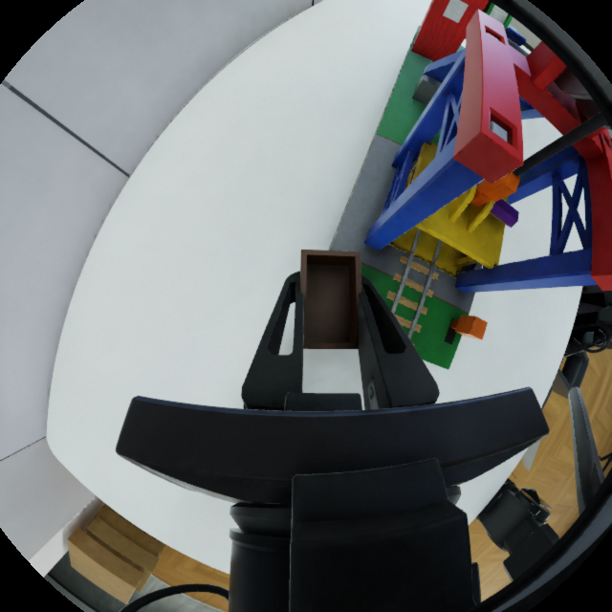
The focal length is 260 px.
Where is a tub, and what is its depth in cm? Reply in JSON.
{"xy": [333, 273], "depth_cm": 12.3}
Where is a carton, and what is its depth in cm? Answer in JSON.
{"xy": [131, 531], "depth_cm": 59.8}
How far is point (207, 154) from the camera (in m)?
0.214
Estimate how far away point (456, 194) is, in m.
0.070
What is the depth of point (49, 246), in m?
0.155
